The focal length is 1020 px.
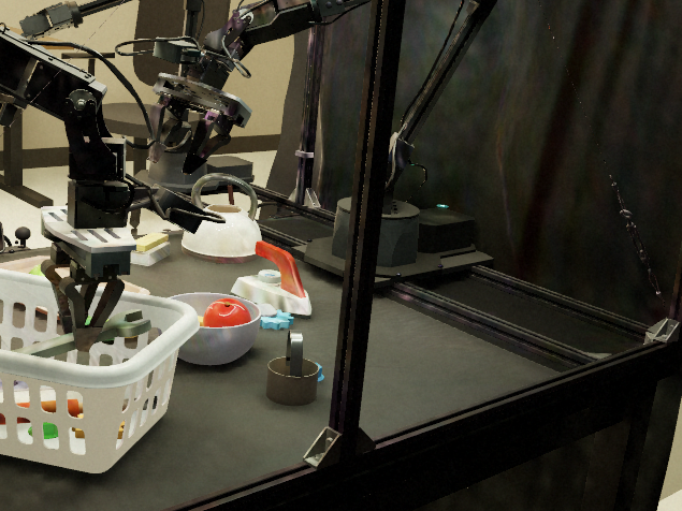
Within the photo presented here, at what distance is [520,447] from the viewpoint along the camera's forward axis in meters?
1.179

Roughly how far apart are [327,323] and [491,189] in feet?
1.361

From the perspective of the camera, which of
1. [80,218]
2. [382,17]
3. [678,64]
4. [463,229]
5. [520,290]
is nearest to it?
[382,17]

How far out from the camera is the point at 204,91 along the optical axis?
1.409 meters

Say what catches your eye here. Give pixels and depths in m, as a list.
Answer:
- metallic cookie cutter (301, 383): 1.066 m
- white basket (43, 373): 0.842 m

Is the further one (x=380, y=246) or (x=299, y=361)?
(x=380, y=246)

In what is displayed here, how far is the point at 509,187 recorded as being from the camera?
1544 millimetres

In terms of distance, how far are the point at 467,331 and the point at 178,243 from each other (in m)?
0.508

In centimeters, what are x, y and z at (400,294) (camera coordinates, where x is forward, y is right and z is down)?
(144.7, 8.4, 5.6)

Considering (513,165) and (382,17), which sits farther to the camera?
(513,165)

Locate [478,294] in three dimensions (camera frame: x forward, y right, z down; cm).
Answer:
(150.3, 20.2, 5.8)

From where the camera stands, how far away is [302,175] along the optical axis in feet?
5.986

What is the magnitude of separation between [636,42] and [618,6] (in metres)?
0.054

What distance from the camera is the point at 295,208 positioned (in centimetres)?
185.8

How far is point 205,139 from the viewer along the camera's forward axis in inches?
54.34

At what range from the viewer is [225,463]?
3.089ft

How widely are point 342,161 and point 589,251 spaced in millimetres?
521

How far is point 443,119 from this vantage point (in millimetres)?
1653
